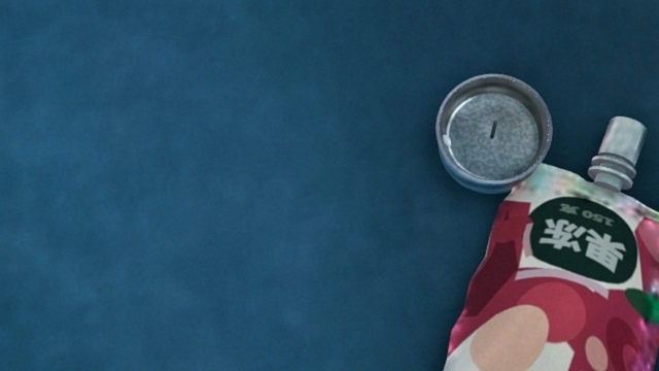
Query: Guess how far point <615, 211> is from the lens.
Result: 58.2 cm.
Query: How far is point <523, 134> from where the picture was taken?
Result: 59.8 cm.
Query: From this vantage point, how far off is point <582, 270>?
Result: 56.0 cm.
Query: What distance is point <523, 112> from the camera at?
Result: 60.1 cm.
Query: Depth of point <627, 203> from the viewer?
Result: 58.7 cm.
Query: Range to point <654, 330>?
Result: 57.2 cm.
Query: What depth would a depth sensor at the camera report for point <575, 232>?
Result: 57.1 cm.
